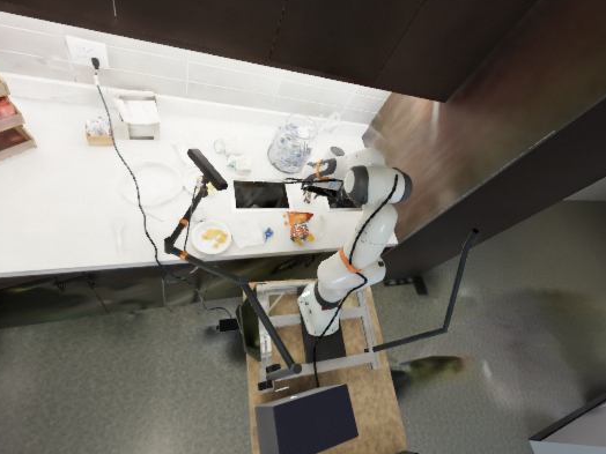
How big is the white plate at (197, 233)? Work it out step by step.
Real span ≈ 14.9 cm
Edges: (211, 219), (211, 254)
Span in the image = 254 - 219 = 35 px
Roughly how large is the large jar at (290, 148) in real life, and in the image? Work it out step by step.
Real span ≈ 30.4 cm
Edges: (279, 170), (307, 115)
Span in the image = √((307 - 279)² + (170 - 115)²) = 62 px
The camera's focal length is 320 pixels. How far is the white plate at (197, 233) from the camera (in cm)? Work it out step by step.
Depth = focal length × real span / span in the image = 320 × 14.9 / 35 = 136.2 cm
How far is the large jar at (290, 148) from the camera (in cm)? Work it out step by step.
Depth = focal length × real span / span in the image = 320 × 30.4 / 62 = 156.9 cm
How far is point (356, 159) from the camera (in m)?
1.023
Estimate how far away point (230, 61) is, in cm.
136.9
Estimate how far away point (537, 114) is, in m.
1.077
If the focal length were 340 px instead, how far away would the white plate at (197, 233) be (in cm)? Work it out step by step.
Depth = focal length × real span / span in the image = 340 × 14.9 / 35 = 144.7 cm
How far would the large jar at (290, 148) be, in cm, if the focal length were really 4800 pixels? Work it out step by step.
Depth = focal length × real span / span in the image = 4800 × 30.4 / 62 = 2353.5 cm
